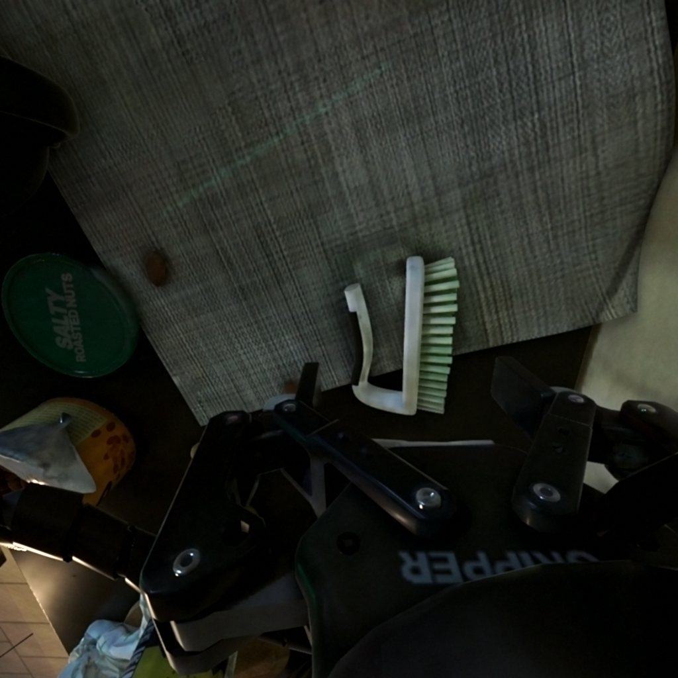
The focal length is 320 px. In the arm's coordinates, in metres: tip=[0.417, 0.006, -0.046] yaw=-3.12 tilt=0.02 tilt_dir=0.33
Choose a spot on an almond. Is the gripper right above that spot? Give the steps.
Almond: pixel (155, 270)
Spot straight below the gripper: (388, 331)
Offset right in the image ≈ -0.148 m
Offset up in the image ≈ 0.047 m
Image right, in the arm's axes = (cos(yaw), sin(yaw)) = (cos(-3.12), sin(-3.12)) = (-1.000, -0.022)
Image up, in the arm's axes = (-sin(yaw), cos(yaw)) = (0.022, -1.000)
Move = offset right × image right + offset up × image up = -0.148 × (-1.000, -0.022) + 0.047 × (0.022, -1.000) = (0.149, -0.044) m
New position = tip + move = (0.417, 0.006) + (0.149, -0.044) = (0.566, -0.038) m
Distance to move = √(0.149² + (-0.044)²) = 0.155 m
Lined up (within 0.02 m)? 0.155 ≥ 0.02, so no
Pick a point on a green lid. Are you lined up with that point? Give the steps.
Green lid: pixel (68, 287)
Spot straight below the gripper: (388, 331)
Offset right in the image ≈ -0.208 m
Offset up in the image ≈ 0.038 m
Image right, in the arm's axes = (cos(yaw), sin(yaw)) = (cos(-3.12), sin(-3.12)) = (-1.000, -0.022)
Image up, in the arm's axes = (-sin(yaw), cos(yaw)) = (0.022, -1.000)
Move = offset right × image right + offset up × image up = -0.208 × (-1.000, -0.022) + 0.038 × (0.022, -1.000) = (0.209, -0.033) m
New position = tip + move = (0.417, 0.006) + (0.209, -0.033) = (0.626, -0.027) m
Distance to move = √(0.209² + (-0.033)²) = 0.212 m
Lined up (within 0.02 m)? 0.212 ≥ 0.02, so no
